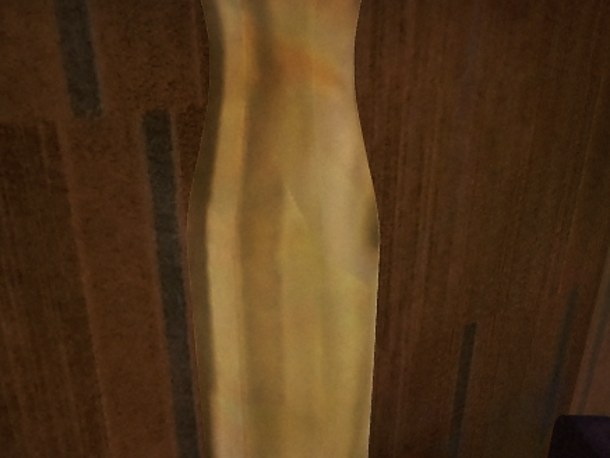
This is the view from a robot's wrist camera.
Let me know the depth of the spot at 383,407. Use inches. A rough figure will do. 55
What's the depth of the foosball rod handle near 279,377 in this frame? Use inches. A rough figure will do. 4
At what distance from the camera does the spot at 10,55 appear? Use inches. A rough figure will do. 30
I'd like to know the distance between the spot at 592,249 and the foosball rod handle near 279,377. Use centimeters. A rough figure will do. 177
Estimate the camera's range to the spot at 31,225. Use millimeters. 846
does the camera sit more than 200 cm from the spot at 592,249 No
